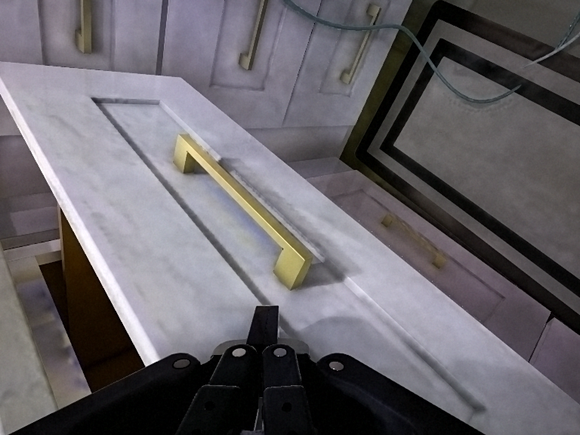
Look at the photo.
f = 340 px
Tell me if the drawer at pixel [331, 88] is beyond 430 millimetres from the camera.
Yep
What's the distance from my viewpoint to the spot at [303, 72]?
Around 655 millimetres
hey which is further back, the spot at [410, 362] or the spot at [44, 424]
The spot at [410, 362]
